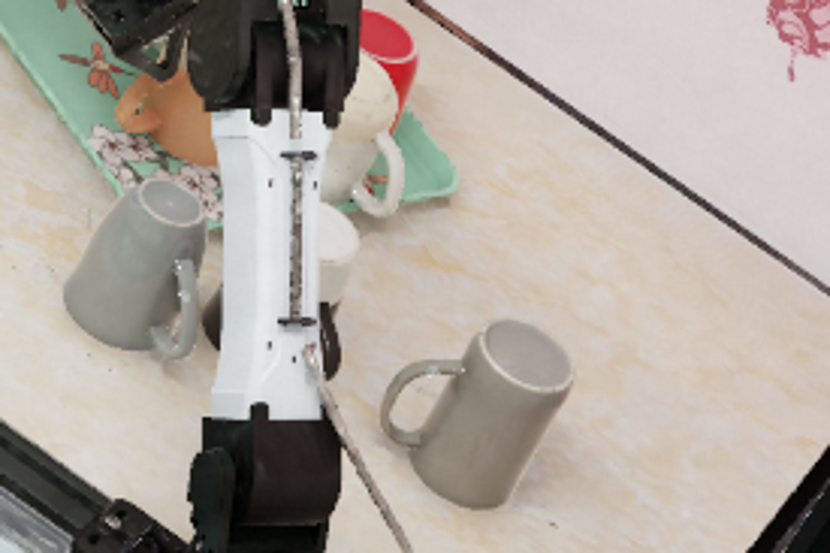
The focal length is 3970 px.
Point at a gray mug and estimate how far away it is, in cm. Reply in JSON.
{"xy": [475, 403], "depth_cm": 271.1}
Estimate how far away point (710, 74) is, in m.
3.169
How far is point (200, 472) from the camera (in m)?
2.480
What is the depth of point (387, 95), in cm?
290.4
